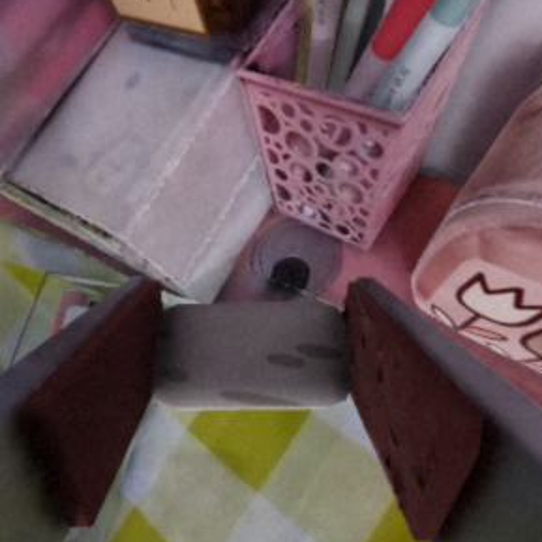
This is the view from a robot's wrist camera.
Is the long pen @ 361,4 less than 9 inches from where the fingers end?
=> Yes.
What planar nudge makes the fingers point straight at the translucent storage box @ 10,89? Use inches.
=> Left 4.0 inches, up 2.5 inches.
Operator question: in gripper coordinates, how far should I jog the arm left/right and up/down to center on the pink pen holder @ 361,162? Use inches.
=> Right 1.7 inches, up 1.4 inches.
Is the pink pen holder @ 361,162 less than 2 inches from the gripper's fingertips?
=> No.
